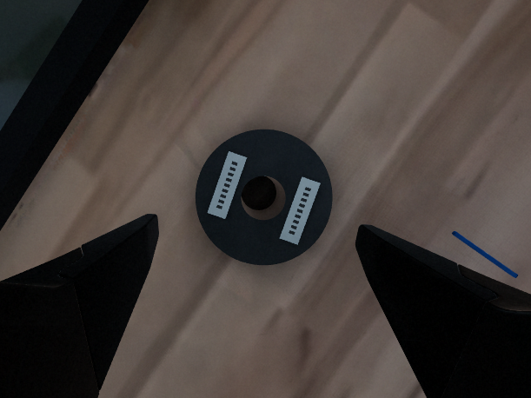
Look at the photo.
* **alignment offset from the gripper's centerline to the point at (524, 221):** Right: 173mm / down: 24mm.
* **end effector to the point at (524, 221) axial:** 63mm.
